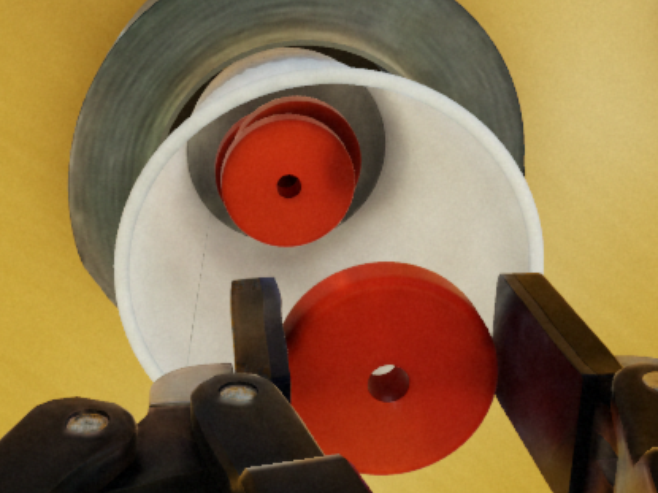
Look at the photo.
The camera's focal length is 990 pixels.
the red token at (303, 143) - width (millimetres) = 37
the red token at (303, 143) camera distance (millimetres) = 269
